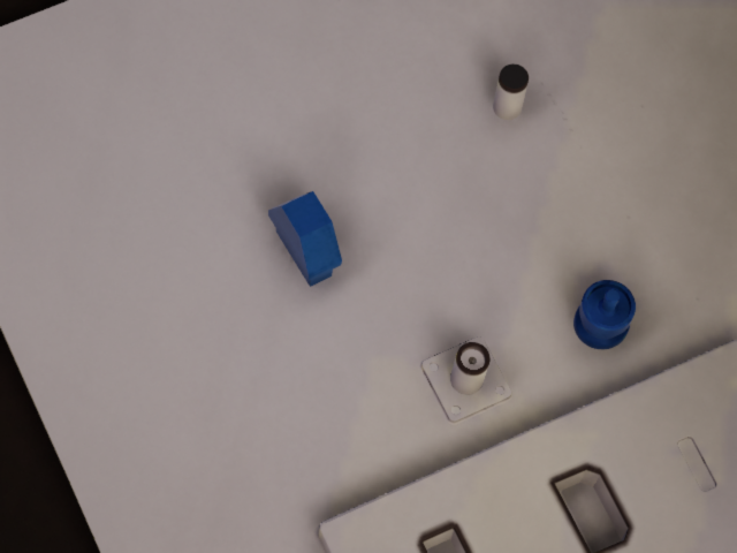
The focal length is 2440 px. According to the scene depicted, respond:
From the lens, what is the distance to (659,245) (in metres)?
0.627

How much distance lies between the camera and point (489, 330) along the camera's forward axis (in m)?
0.616

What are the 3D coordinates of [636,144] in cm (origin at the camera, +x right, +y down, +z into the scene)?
(7.0, -3.4, 63.7)

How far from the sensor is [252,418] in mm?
604

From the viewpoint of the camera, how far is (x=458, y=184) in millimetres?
630

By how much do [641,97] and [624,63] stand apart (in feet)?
0.035

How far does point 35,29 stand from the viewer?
0.642m

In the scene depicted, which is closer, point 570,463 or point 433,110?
point 570,463

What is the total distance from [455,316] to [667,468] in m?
0.066

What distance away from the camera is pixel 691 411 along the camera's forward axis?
601 mm

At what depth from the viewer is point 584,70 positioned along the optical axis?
0.644 m

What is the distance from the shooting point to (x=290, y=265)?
620 millimetres

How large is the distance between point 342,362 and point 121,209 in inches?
2.75

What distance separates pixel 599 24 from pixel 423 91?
0.169 ft

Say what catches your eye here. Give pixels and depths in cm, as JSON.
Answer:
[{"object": "small blue connector", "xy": [602, 328], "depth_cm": 60.2}, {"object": "small blue upright block", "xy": [297, 230], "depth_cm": 59.6}]

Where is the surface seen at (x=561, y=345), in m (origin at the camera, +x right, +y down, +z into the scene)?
(0.049, 0.017, 0.615)
